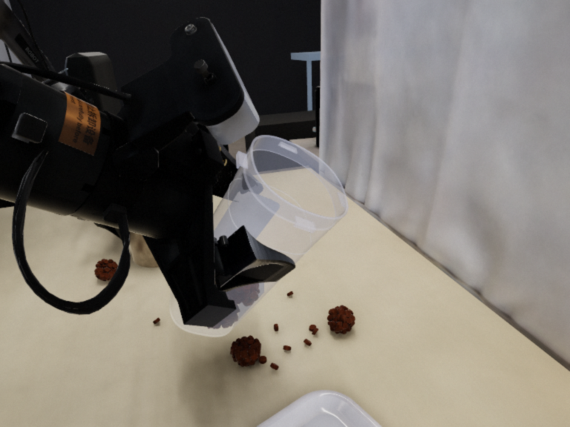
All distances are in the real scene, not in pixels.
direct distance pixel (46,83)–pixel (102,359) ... 0.44 m
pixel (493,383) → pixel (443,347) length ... 0.05 m
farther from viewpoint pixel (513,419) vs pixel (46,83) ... Pixel (46,83)
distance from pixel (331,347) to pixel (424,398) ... 0.10 m
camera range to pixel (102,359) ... 0.39 m
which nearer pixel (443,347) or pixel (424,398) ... Pixel (424,398)
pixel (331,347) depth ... 0.39 m
